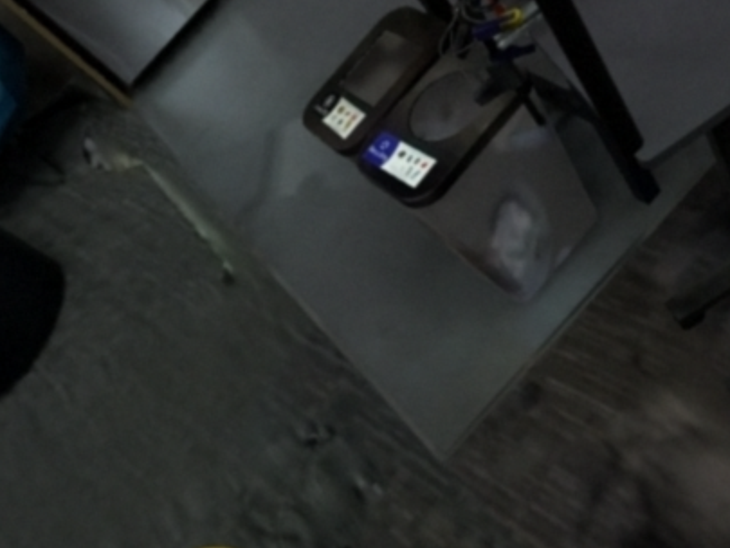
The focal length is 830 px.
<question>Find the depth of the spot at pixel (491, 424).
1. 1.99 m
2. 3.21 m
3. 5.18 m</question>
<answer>1</answer>
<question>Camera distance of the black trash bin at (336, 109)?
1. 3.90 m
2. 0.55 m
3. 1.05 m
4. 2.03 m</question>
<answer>4</answer>
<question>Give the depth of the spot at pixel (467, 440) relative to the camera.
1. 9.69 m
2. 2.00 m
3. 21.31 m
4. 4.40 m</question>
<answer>2</answer>
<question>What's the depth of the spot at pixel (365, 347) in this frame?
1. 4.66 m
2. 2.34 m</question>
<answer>2</answer>
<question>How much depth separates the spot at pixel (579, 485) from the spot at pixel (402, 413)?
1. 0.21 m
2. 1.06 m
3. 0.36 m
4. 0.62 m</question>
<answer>3</answer>
